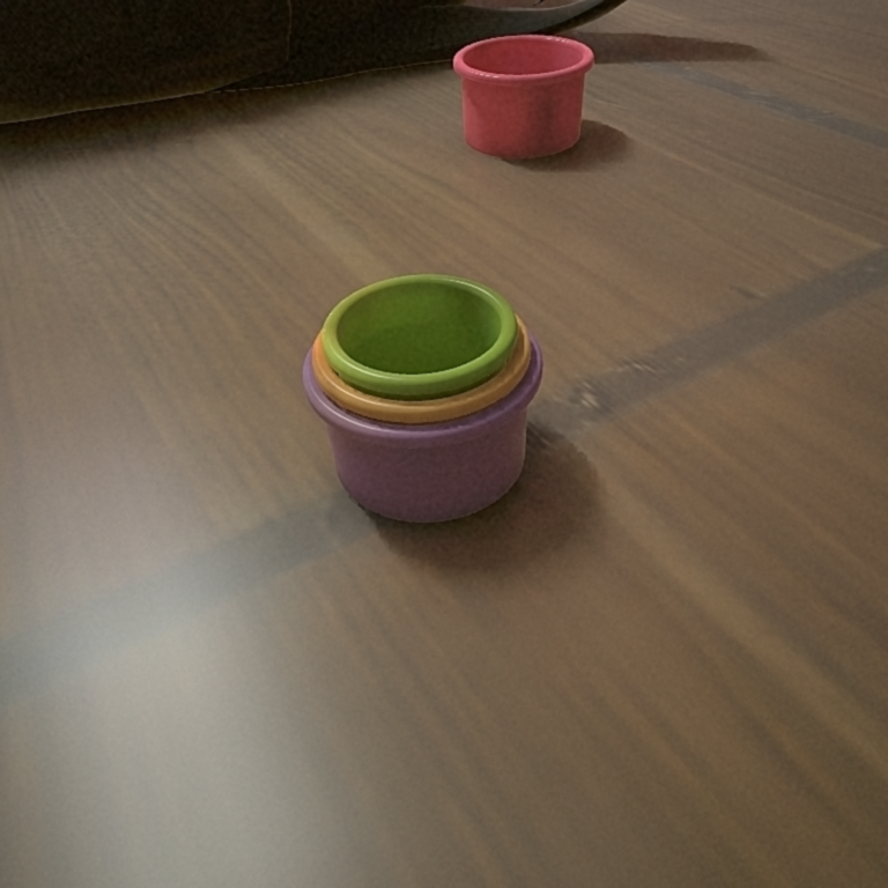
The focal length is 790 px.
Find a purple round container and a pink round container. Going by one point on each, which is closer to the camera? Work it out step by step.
Purple round container: pixel (467, 472), depth ≈ 20.1 cm
Pink round container: pixel (538, 76), depth ≈ 35.9 cm
Comparison: 20.1 < 35.9
Answer: purple round container
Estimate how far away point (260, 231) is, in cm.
34.4
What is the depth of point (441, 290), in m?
0.219
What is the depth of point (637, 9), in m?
0.577
